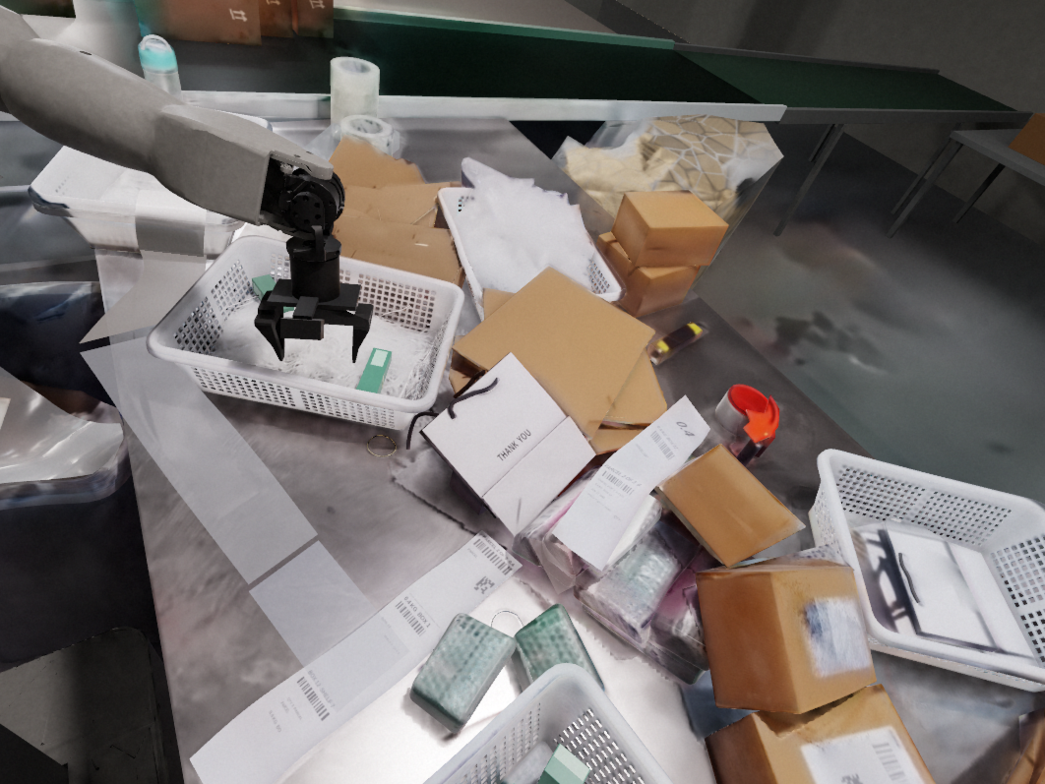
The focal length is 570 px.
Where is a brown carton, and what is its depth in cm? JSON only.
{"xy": [764, 659], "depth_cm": 61.7}
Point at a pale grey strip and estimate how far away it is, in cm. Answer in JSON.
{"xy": [253, 534], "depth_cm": 72.8}
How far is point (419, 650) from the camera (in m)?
0.680
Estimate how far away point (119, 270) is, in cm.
100.6
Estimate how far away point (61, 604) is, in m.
1.040
